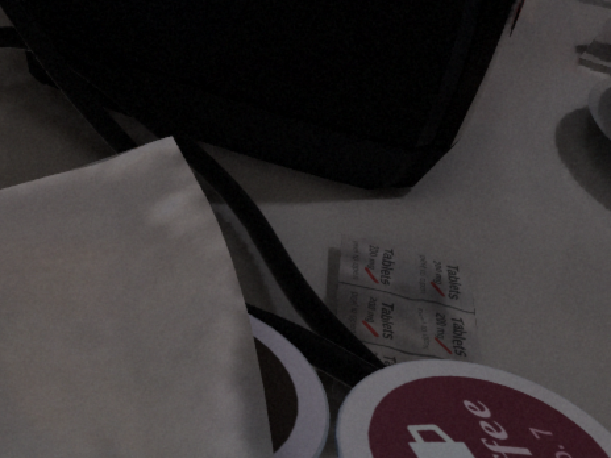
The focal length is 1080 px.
How far is pixel 242,419 from where the picture was taken?
143 millimetres.
Pixel 203,277 or pixel 1,67: which one is farther away from the camera?
Pixel 1,67.
How long would a straight line from pixel 1,67 to pixel 32,261 be?
190 millimetres.
Estimate, in the real 3D scene, the distance from pixel 560,303 to pixel 203,277.
161 millimetres.
